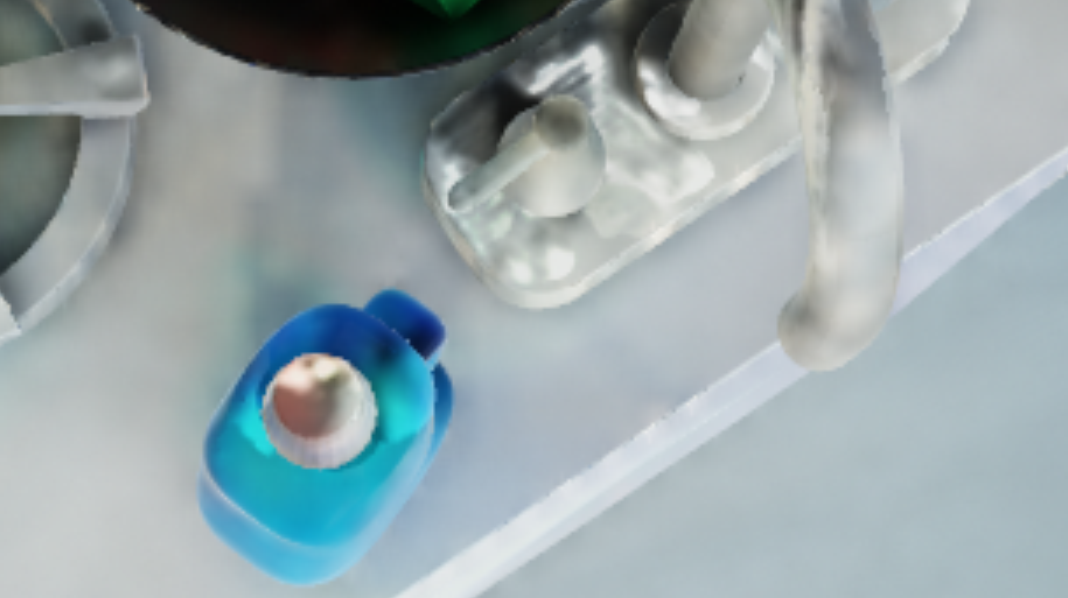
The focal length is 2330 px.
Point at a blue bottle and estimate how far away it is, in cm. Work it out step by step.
Pixel: (358, 498)
Opposite edges: (241, 559), (416, 297)
Apparent size = sqrt((416 - 241)^2 + (559 - 297)^2) = 315 px
Physical size ≈ 7.5 cm
Distance = focal length * physical size / apparent size = 2330 * 7.5 / 315 = 55.5 cm
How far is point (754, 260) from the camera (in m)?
0.63
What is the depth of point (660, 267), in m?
0.63
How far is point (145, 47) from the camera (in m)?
0.63
